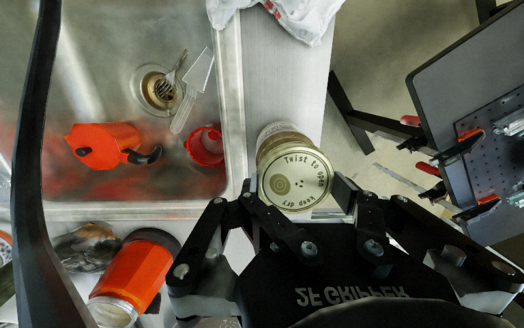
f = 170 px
### How far forward must the end effector still travel before its fingertips draw even with the red coffee pot @ [114, 148] (cm)?
about 19.5 centimetres

### Looking down the gripper's axis, how far ahead of the tips is the red cup @ [194, 145] (cm)?
about 23.9 centimetres

### How far does the red cup @ [194, 145] sit to either side of the jaws (cm)?
18.5 centimetres to the left

### How distant is the clear plastic cake server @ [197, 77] from the gripper fingertips (cm)?
about 33.9 centimetres

### How far is the red coffee pot @ [114, 148] laterally from where the fingertips are (cm)?
33.4 centimetres to the left

